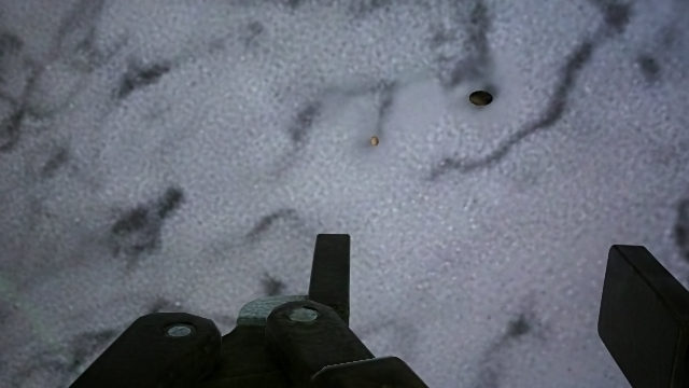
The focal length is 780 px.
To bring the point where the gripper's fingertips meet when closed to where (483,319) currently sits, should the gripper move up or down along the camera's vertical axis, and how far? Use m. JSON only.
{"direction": "down", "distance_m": 0.025}

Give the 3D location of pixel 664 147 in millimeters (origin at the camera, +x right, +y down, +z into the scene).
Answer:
(103, -15, 251)

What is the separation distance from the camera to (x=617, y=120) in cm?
24.9

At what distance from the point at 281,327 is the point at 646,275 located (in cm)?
7.4

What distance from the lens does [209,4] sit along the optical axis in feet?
0.780

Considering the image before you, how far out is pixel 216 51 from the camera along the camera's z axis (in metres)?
0.242

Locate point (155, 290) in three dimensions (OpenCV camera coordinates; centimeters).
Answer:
(-6.4, 3.3, 26.5)

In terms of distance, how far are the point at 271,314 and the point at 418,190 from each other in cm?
14.0

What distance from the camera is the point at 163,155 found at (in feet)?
0.824

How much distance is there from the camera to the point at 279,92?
0.245 m

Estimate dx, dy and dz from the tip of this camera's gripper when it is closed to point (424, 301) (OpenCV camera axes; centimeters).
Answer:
(-0.1, 1.9, 9.4)

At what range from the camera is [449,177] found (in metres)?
0.254

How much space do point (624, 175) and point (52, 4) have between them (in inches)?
7.39

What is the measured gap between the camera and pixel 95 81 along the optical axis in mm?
244

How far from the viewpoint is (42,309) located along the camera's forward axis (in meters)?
0.267

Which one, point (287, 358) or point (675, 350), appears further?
point (675, 350)

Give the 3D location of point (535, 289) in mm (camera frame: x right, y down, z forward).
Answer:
(65, 32, 266)

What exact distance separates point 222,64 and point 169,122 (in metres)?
0.025

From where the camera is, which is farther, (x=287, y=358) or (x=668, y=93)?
(x=668, y=93)

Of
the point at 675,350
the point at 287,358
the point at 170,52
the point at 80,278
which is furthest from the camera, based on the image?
the point at 80,278

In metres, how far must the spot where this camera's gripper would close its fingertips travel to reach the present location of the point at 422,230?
0.087

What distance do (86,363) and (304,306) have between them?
17.5 centimetres

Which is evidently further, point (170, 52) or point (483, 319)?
point (483, 319)

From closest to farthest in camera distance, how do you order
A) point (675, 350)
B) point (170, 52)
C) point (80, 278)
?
1. point (675, 350)
2. point (170, 52)
3. point (80, 278)

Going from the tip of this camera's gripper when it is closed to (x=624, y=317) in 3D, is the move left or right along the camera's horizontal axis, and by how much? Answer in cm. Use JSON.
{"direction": "right", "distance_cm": 2.8}

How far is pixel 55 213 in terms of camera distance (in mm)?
257

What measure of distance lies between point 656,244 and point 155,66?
173 mm
